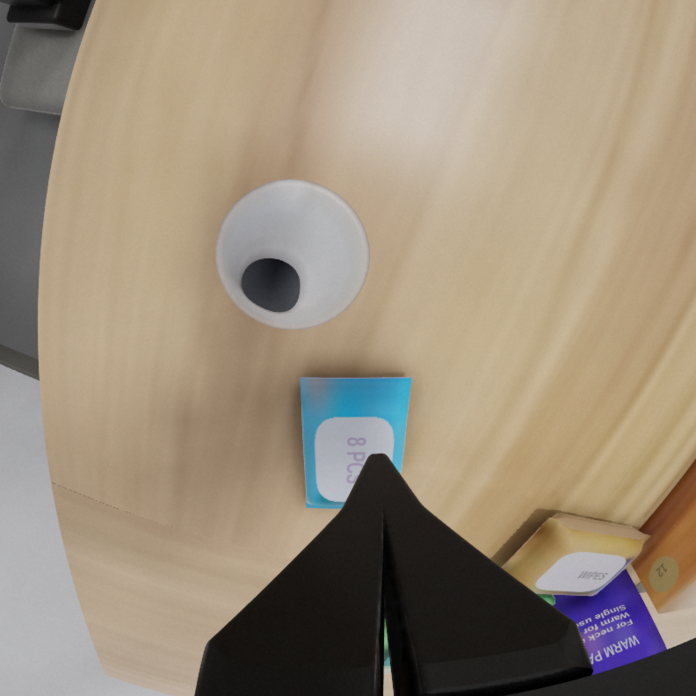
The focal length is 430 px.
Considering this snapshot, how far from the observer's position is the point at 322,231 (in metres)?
0.179

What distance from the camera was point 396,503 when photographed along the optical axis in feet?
0.254

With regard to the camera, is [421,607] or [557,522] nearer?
[421,607]

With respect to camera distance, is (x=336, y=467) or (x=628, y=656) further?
(x=628, y=656)

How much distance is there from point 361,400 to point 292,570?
0.146 metres

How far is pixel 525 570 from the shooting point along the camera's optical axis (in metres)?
0.261

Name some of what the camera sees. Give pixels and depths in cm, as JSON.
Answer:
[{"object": "white round disc", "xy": [281, 232], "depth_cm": 17.9}, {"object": "brown cardboard box", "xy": [679, 574], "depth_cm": 22.9}, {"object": "tan wipes packet", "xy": [582, 559], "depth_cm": 25.0}]

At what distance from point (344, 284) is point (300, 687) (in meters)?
0.168

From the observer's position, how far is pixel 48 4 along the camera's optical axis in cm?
41.1

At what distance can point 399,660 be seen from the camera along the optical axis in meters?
0.076

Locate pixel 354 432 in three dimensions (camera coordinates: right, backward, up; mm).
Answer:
(3, -204, -40)

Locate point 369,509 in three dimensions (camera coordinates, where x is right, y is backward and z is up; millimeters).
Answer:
(4, -76, -30)

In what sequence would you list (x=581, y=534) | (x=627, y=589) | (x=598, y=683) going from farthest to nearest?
(x=627, y=589), (x=581, y=534), (x=598, y=683)

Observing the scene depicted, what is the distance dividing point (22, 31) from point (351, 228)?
2.843 feet

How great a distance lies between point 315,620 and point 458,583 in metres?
0.019

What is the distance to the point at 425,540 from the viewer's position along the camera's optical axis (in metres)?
0.063

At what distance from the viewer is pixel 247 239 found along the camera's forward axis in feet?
0.590

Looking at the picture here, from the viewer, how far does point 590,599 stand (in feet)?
0.984
